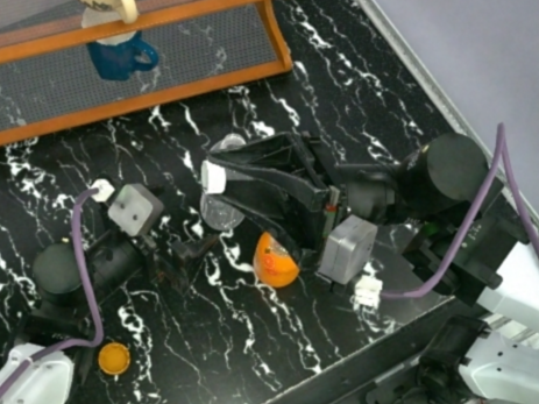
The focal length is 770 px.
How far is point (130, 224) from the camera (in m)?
0.79
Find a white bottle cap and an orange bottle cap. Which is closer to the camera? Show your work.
White bottle cap: at (213, 177), depth ≈ 68.5 cm
Orange bottle cap: at (112, 359), depth ≈ 101.4 cm
Compare the depths: 68.5 < 101.4
Closer to the camera: white bottle cap
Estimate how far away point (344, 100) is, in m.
1.19
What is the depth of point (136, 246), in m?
0.83
